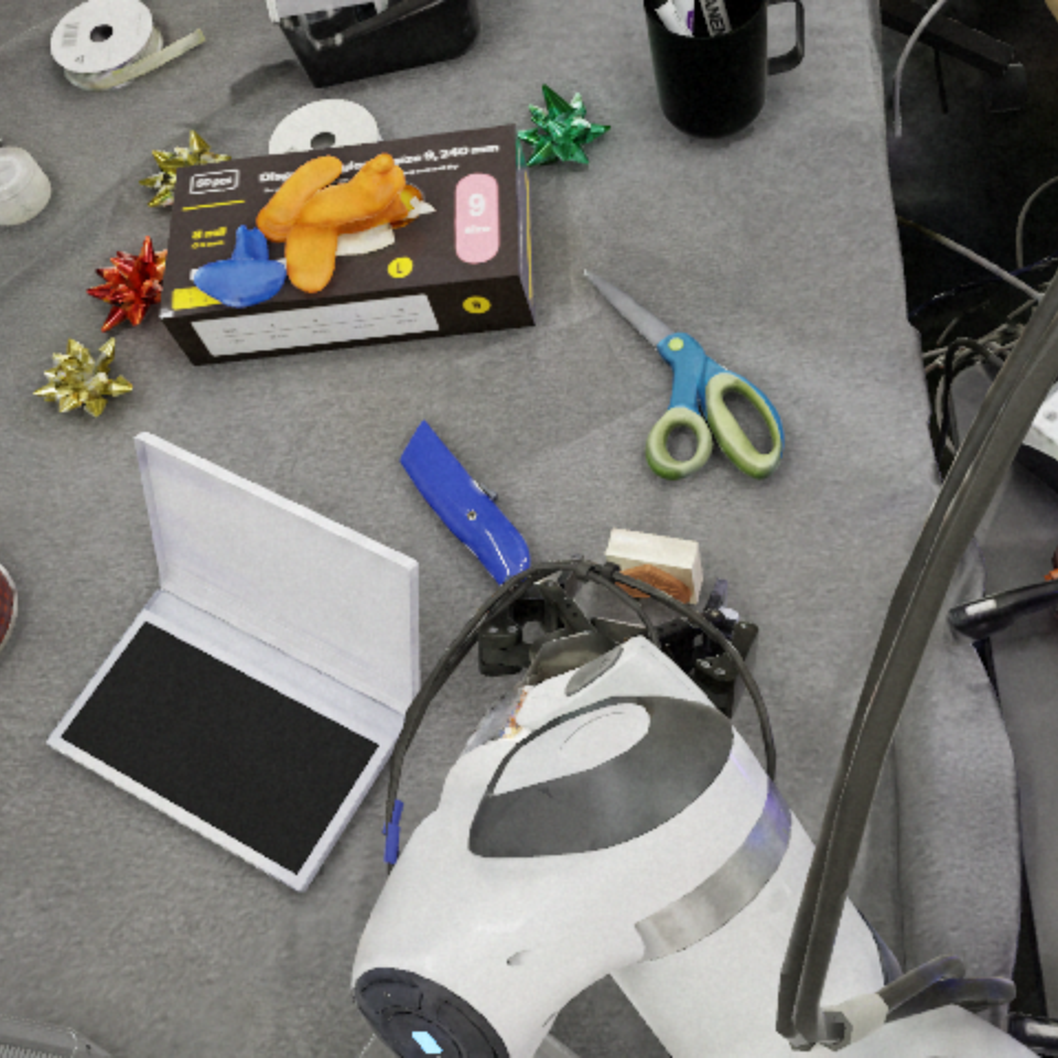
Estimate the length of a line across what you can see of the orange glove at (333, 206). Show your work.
Physical size ≈ 9.7 cm
Edges: (284, 250), (391, 157)
Size in pixels = √((391 - 284)² + (250 - 157)²) = 142 px
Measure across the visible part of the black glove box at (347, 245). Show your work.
Physical size ≈ 24.5 cm
Edges: (165, 267), (531, 224)
Size in pixels = √((531 - 165)² + (267 - 224)²) = 369 px
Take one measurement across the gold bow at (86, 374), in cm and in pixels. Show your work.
Physical size ≈ 5.3 cm
Edges: (53, 401), (114, 354)
Size in pixels = √((114 - 53)² + (401 - 354)²) = 77 px
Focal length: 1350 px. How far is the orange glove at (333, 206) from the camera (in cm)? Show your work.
Depth = focal length · physical size / size in pixels = 1350 · 9.7 / 142 = 92.2 cm
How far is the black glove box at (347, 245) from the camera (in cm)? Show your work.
Depth = focal length · physical size / size in pixels = 1350 · 24.5 / 369 = 89.6 cm
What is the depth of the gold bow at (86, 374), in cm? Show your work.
Depth = focal length · physical size / size in pixels = 1350 · 5.3 / 77 = 92.9 cm
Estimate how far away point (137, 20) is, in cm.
107.0
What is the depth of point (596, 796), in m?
0.490
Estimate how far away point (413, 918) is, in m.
0.510
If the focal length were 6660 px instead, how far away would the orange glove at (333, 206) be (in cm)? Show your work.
Depth = focal length · physical size / size in pixels = 6660 · 9.7 / 142 = 454.9 cm
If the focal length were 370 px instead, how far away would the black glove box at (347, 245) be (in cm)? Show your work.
Depth = focal length · physical size / size in pixels = 370 · 24.5 / 369 = 24.6 cm
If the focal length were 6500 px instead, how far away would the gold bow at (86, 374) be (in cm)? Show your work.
Depth = focal length · physical size / size in pixels = 6500 · 5.3 / 77 = 447.4 cm
